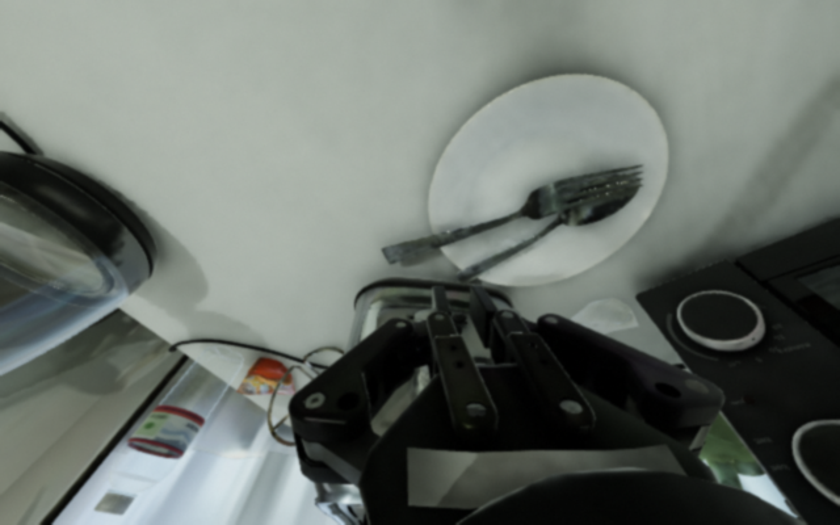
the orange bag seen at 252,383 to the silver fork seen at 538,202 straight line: 0.526 m
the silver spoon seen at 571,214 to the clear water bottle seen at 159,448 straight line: 0.526 m
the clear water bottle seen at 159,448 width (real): 0.064 m
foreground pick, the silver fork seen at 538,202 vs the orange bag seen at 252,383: the silver fork
